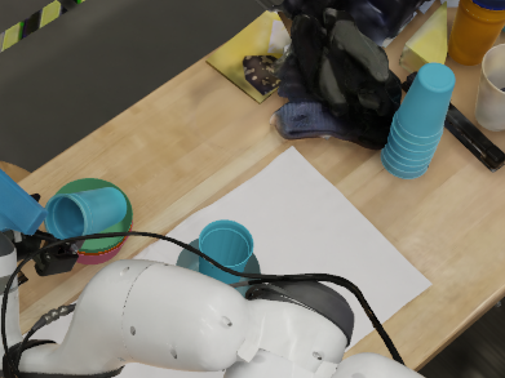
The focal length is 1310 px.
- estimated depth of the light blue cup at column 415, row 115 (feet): 6
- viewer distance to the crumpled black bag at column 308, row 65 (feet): 7
